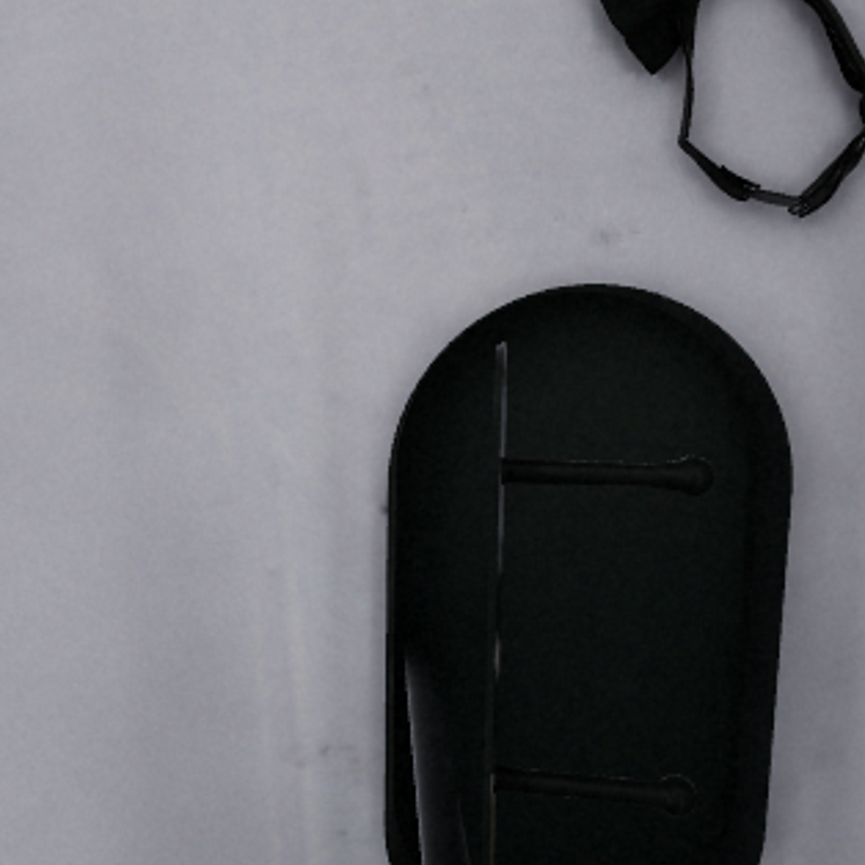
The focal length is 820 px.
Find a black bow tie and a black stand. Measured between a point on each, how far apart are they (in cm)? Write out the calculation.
Black bow tie: at (665, 1), depth ≈ 31.4 cm
Black stand: at (544, 720), depth ≈ 36.3 cm
Offset in the image plane ≈ 29.4 cm
Depth offset = 36.3 − 31.4 = 4.9 cm
Straight-line distance = √(offset in the image plane² + depth offset²) = √(29.4² + 4.9²) = 29.8 cm
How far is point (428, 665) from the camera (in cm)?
31.0
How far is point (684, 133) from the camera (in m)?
0.318
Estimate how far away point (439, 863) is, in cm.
19.0
